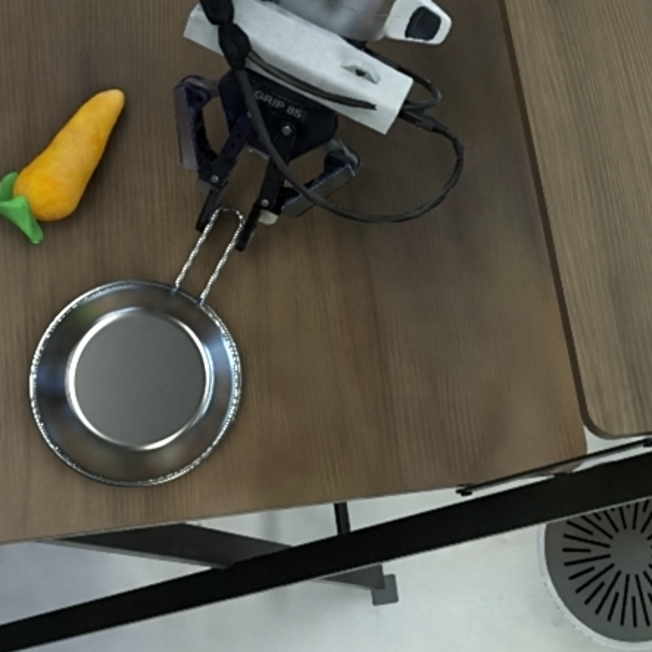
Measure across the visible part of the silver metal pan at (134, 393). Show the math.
Real span: about 13.0 cm
Edge pixels: (114, 282), (218, 444)
Span in the image = sqrt((218 - 114)^2 + (444 - 282)^2) = 193 px
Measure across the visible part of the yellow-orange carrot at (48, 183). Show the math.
Real span: about 10.8 cm
Edge pixels: (10, 220), (117, 119)
Span in the image = sqrt((117 - 10)^2 + (220 - 119)^2) = 147 px
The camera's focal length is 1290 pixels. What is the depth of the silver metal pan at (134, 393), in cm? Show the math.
Depth = focal length * real span / span in the image = 1290 * 13.0 / 193 = 86.9 cm
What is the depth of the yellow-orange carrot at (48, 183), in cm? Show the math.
Depth = focal length * real span / span in the image = 1290 * 10.8 / 147 = 94.8 cm
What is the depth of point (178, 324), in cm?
86.1
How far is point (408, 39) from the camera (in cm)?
86.2
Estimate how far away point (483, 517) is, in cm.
96.5
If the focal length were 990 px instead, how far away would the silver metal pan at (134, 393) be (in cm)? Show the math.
Depth = focal length * real span / span in the image = 990 * 13.0 / 193 = 66.7 cm
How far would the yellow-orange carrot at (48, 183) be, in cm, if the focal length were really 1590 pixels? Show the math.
Depth = focal length * real span / span in the image = 1590 * 10.8 / 147 = 116.8 cm
